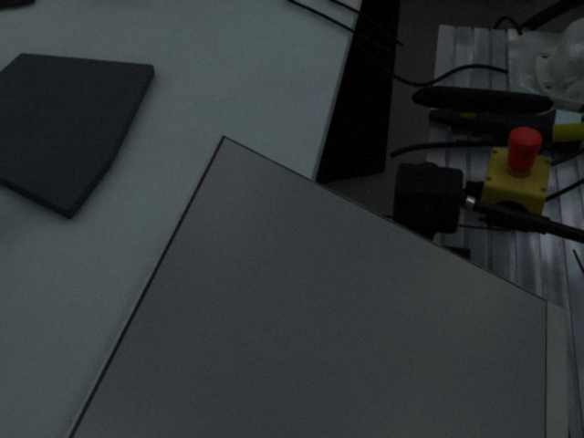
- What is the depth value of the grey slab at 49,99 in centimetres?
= 92.9
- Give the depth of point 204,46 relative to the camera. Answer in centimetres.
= 104.6
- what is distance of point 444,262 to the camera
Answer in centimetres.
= 66.6
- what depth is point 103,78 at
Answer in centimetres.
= 96.2
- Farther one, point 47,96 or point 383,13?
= point 383,13
